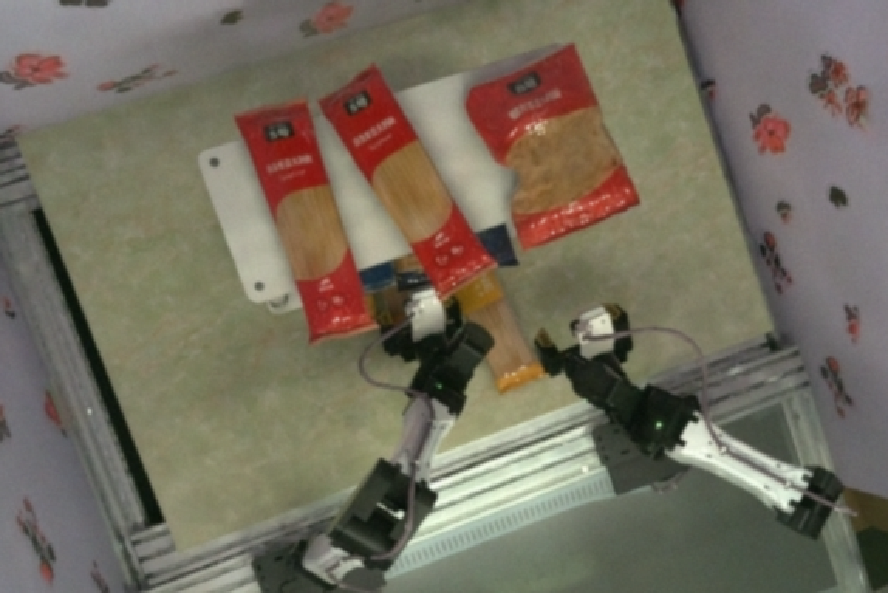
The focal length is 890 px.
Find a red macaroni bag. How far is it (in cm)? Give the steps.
Location: (570, 172)
Opposite edges: (517, 69), (583, 229)
Size in the image = √((583 − 517)² + (229 − 69)²) = 173 px
Actual size ≈ 21.8 cm
Distance from the camera = focal length × actual size / size in the image = 890 × 21.8 / 173 = 112.2 cm
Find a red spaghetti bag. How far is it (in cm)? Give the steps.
Location: (376, 147)
Opposite edges: (346, 84), (469, 283)
Size in the image = √((469 − 346)² + (283 − 84)²) = 234 px
Actual size ≈ 28.9 cm
Distance from the camera = focal length × actual size / size in the image = 890 × 28.9 / 234 = 109.9 cm
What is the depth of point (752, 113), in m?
1.487
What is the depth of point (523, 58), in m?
1.172
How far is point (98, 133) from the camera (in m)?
1.404
